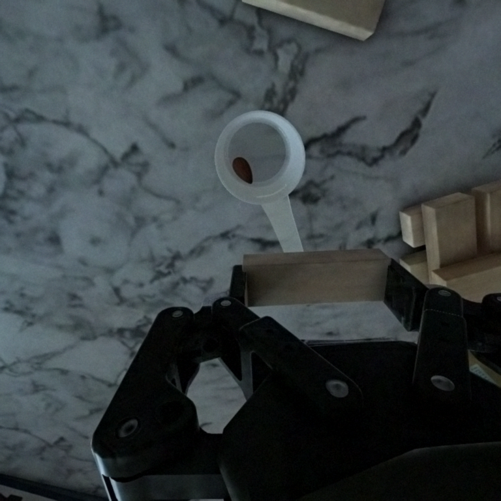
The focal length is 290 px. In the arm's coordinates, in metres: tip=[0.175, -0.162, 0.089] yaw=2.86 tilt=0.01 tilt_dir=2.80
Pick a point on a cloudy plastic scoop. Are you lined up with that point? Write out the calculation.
Cloudy plastic scoop: at (276, 168)
Where the gripper would land: (301, 255)
Gap right in the picture ≈ -0.013 m
Gap up in the picture ≈ 0.052 m
Picture right, in the arm's axes = (cos(yaw), sin(yaw)) = (cos(2.86), sin(2.86)) = (-0.961, 0.278)
Picture up, in the arm's axes = (-sin(yaw), cos(yaw)) = (-0.278, -0.961)
Move = gap right * picture right + gap up * picture up = -0.013 * (-0.961, 0.278) + 0.052 * (-0.278, -0.961) = (-0.002, -0.054) m
New position = tip + move = (0.175, -0.162) + (-0.002, -0.054) = (0.173, -0.216) m
Length of the move = sqrt((-0.002)^2 + (-0.054)^2) = 0.054 m
Lined up (within 0.02 m)? 0.054 >= 0.02, so no
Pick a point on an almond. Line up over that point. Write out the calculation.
Almond: at (243, 169)
Where the gripper would land: (301, 255)
Gap right in the picture ≈ -0.035 m
Gap up in the picture ≈ 0.053 m
Picture right, in the arm's axes = (cos(yaw), sin(yaw)) = (cos(2.86), sin(2.86)) = (-0.961, 0.278)
Picture up, in the arm's axes = (-sin(yaw), cos(yaw)) = (-0.278, -0.961)
Move = gap right * picture right + gap up * picture up = -0.035 * (-0.961, 0.278) + 0.053 * (-0.278, -0.961) = (0.019, -0.061) m
New position = tip + move = (0.175, -0.162) + (0.019, -0.061) = (0.194, -0.223) m
Length of the move = sqrt(0.019^2 + (-0.061)^2) = 0.064 m
Lined up before the move (within 0.02 m)? 0.064 >= 0.02, so no
